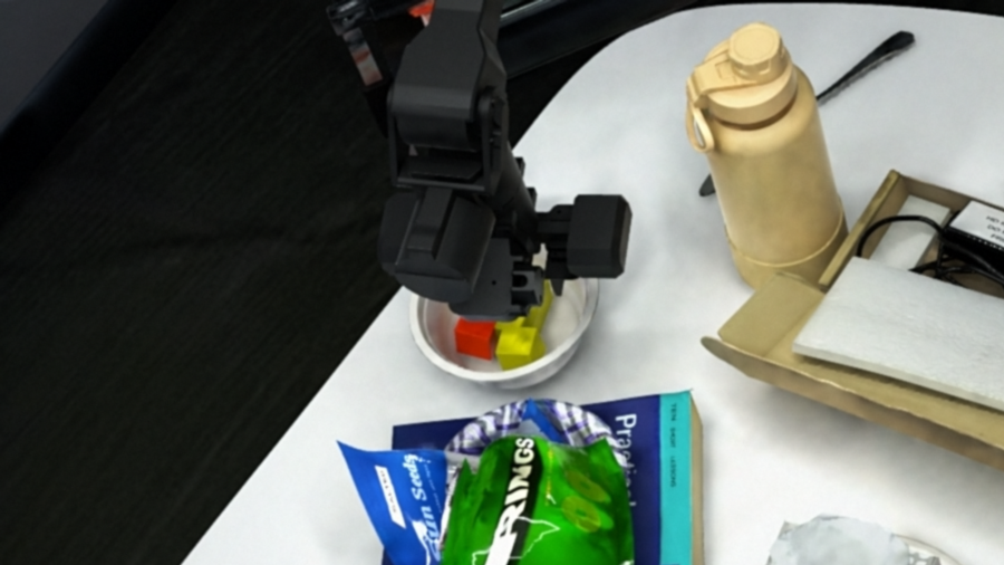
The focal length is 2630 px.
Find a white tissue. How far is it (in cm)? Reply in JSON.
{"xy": [842, 558], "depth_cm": 174.1}
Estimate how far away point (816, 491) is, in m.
2.00
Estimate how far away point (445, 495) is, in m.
1.95
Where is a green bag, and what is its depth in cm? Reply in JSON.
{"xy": [585, 525], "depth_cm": 188.9}
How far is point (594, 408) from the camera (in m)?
2.03
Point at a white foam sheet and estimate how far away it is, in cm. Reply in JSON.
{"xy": [927, 342], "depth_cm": 195.6}
